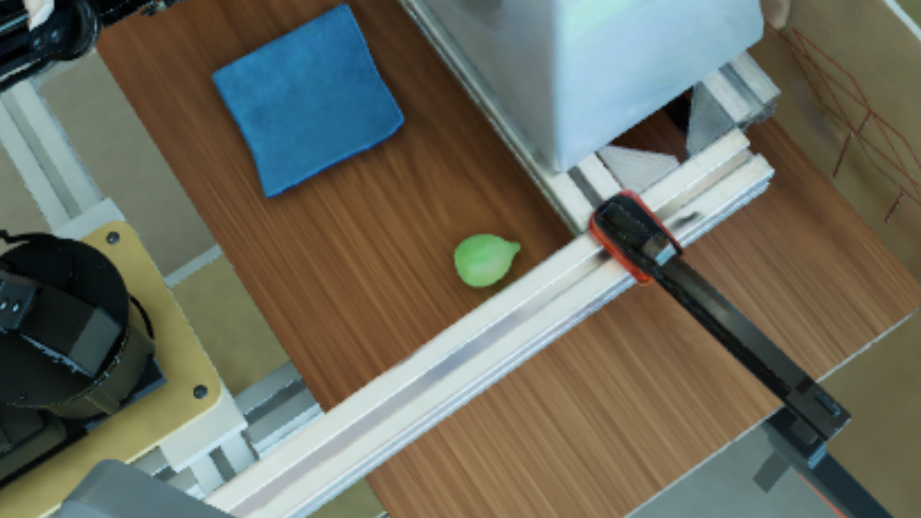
What's the actual width across the blue cloth? Use metres.
0.106

What's the depth of the blue cloth in this frame? Use metres.
1.032

